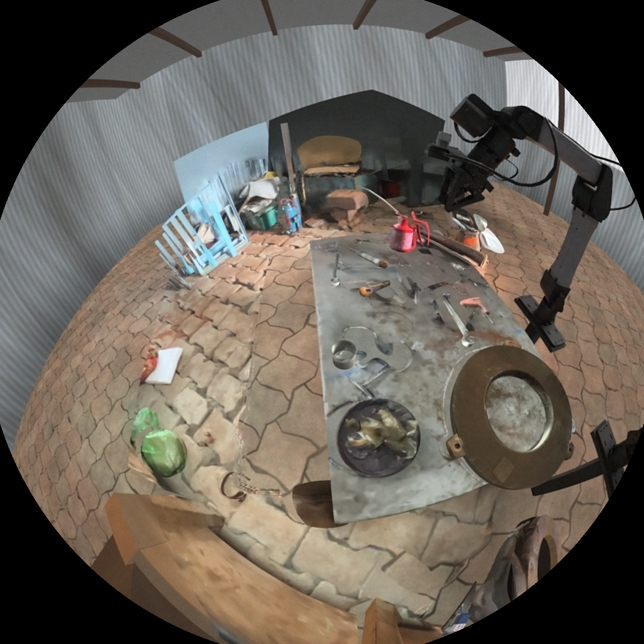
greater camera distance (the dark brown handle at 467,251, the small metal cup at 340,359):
the dark brown handle
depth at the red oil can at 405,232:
71.6 centimeters
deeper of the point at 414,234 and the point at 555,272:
the point at 414,234
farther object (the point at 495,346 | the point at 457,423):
the point at 495,346
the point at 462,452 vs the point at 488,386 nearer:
the point at 462,452
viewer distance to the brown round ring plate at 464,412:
34.4 centimeters
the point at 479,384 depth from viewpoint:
37.5 centimeters
